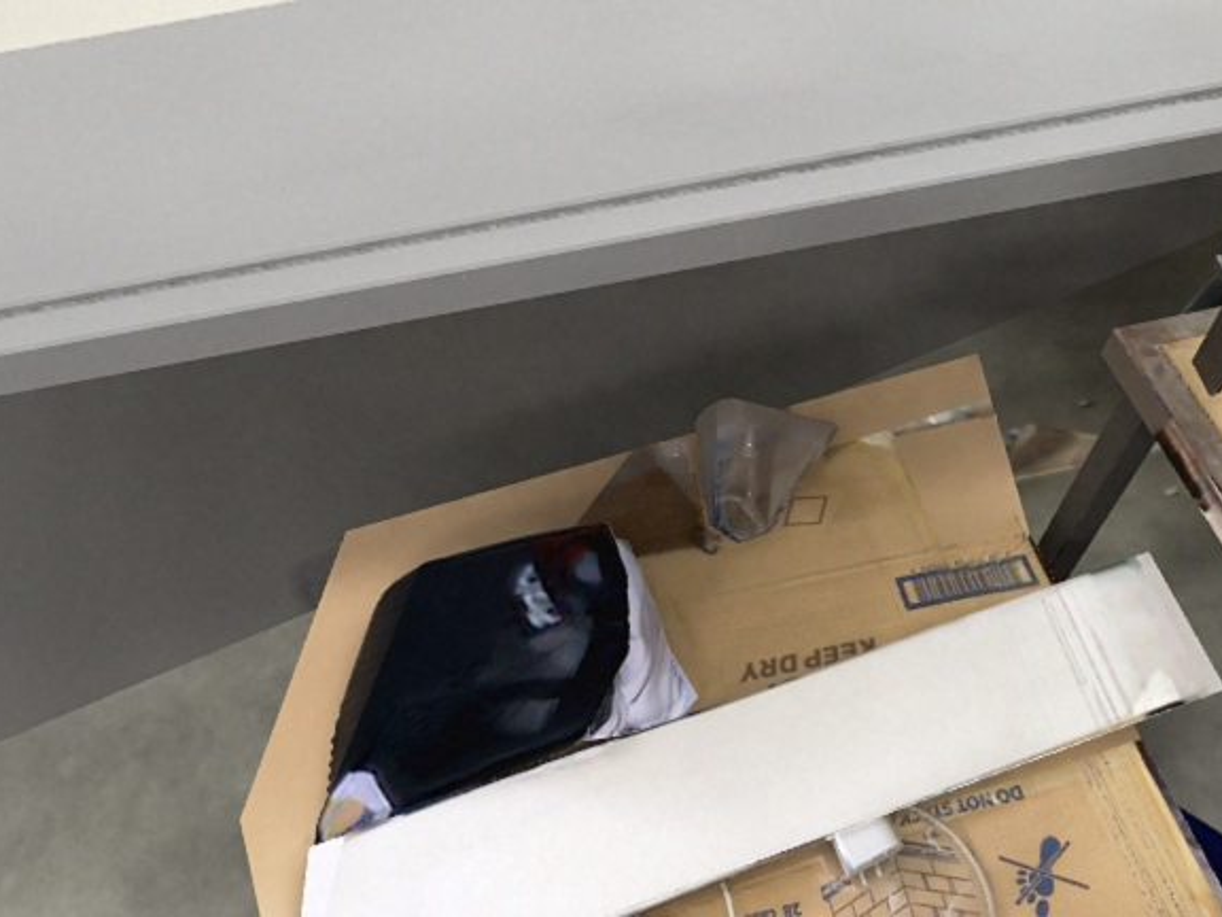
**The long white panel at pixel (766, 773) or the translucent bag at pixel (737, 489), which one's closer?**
the long white panel

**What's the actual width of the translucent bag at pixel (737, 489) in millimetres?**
around 123 millimeters

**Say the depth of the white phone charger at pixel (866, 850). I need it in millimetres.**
around 816 millimeters

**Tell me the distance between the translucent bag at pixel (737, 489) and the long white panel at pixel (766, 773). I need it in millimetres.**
around 272 millimeters

